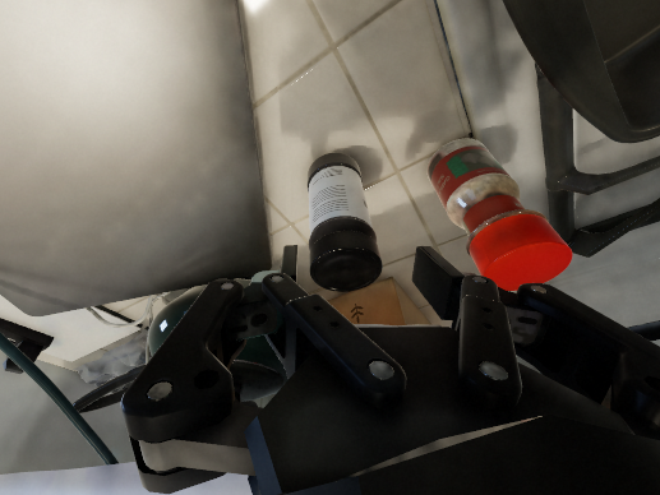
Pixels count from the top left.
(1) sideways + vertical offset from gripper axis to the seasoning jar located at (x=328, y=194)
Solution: left 10 mm, up 25 mm
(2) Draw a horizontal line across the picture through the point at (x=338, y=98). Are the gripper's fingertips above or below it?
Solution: below
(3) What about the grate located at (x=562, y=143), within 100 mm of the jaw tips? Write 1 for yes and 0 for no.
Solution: 0
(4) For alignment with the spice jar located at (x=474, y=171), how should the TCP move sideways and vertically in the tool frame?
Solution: right 87 mm, up 40 mm
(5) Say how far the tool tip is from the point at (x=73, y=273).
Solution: 253 mm
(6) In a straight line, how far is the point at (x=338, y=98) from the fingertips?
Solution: 119 mm
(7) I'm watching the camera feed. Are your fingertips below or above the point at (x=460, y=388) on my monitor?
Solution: above
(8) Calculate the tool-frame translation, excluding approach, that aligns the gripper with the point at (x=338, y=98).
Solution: left 2 mm, up 87 mm
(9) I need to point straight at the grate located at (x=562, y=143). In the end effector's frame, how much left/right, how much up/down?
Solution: right 180 mm, up 56 mm
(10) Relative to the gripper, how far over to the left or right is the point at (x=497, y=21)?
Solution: right 93 mm
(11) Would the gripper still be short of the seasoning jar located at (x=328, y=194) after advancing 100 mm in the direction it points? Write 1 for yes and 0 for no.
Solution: 0
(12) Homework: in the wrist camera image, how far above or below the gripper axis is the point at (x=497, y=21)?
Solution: up 130 mm
